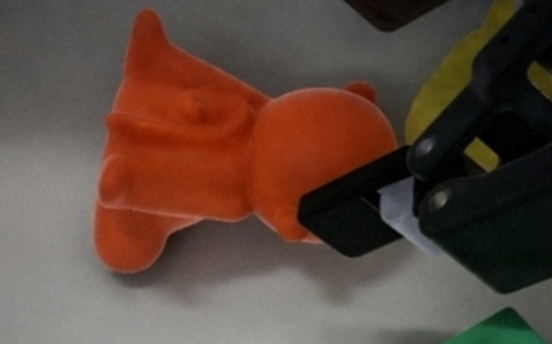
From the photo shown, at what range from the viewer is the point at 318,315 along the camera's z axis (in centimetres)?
43.1

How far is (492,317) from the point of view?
0.360 meters

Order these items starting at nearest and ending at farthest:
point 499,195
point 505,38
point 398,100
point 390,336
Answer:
point 499,195 < point 505,38 < point 390,336 < point 398,100

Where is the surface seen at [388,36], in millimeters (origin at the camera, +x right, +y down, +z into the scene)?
(35, -42, 497)

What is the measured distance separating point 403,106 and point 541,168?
153 millimetres

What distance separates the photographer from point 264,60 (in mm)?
495

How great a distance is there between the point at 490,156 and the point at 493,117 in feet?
0.276

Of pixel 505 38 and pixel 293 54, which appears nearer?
pixel 505 38

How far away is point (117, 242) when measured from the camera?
43.2 cm

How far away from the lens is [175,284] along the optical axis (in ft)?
1.450

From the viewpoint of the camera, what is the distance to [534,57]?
350 millimetres

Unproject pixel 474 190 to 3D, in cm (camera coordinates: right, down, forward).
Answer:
(4.2, 0.4, 33.9)

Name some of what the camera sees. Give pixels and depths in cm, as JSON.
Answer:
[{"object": "orange toy", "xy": [165, 144], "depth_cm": 42.3}]

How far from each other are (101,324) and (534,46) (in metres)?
0.151

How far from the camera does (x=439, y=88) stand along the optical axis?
0.439 m

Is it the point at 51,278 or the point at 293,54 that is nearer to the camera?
the point at 51,278

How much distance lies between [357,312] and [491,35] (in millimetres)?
89

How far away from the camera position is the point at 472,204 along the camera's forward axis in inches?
13.25
